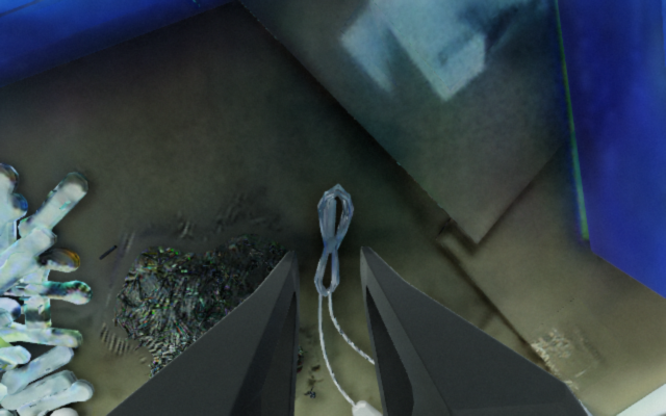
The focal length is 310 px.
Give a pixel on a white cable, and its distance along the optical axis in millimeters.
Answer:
[327, 233], 137 millimeters

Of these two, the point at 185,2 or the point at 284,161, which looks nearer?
the point at 185,2

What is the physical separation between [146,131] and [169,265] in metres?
0.059

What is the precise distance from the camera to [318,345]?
158 millimetres

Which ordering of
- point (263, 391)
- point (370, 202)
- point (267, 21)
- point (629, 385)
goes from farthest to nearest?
1. point (629, 385)
2. point (370, 202)
3. point (267, 21)
4. point (263, 391)

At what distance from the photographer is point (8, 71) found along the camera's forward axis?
10.8 centimetres

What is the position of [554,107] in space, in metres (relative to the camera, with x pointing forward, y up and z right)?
(0.129, 0.042, 0.093)

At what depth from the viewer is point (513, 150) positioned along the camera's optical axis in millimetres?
133

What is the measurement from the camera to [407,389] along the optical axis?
0.293 ft

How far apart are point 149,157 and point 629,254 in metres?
0.195

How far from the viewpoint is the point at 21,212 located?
0.131m

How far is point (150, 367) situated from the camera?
0.157 m

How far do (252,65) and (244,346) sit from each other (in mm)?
107

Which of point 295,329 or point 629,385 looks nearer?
point 295,329

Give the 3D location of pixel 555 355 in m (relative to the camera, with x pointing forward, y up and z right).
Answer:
(0.163, -0.078, 0.118)

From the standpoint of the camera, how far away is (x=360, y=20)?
4.64 inches

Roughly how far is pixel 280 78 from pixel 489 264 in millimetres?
128

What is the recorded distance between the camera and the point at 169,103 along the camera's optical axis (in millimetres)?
126
